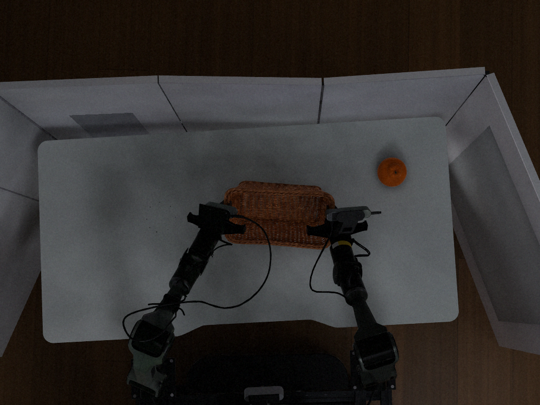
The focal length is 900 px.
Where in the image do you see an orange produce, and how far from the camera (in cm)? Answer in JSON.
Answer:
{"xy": [390, 168], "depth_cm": 254.4}

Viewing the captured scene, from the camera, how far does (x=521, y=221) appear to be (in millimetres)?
2415

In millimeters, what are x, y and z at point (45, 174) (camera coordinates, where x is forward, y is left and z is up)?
(2639, 654, 82)

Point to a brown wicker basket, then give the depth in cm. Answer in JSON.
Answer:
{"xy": [256, 186], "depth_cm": 247.4}

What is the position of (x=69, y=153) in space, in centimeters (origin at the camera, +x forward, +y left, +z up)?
(264.2, 58.4, 14.4)

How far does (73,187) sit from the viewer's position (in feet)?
8.641

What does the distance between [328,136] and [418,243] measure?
0.404 meters

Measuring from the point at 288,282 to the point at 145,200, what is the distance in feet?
1.570

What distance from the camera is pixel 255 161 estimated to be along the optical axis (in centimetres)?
263.1

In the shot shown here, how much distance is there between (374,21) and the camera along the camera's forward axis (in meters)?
3.413

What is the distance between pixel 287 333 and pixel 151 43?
120.0cm

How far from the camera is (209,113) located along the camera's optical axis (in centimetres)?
255.8

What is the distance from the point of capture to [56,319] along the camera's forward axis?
2603mm

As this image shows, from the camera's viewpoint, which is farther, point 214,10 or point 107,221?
point 214,10

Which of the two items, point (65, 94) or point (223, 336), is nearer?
point (65, 94)

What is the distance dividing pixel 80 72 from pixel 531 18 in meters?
1.711

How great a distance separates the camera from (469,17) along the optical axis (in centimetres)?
340.8

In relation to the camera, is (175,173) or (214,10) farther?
(214,10)

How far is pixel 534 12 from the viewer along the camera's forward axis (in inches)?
134.06
